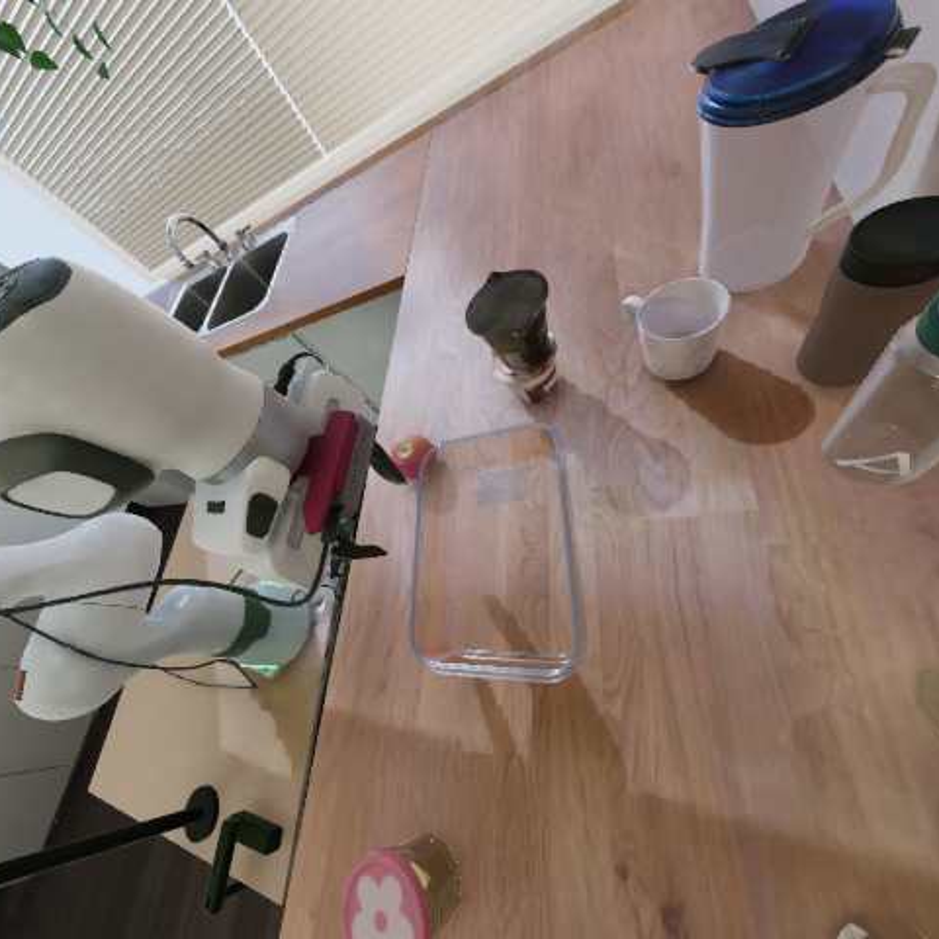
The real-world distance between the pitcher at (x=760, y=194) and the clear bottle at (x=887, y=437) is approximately 0.258m.
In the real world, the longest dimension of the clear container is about 0.278m.
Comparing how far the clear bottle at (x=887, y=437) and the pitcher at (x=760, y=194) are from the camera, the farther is the pitcher.
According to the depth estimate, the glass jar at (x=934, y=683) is 0.268m from the camera.
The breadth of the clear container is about 0.184m.
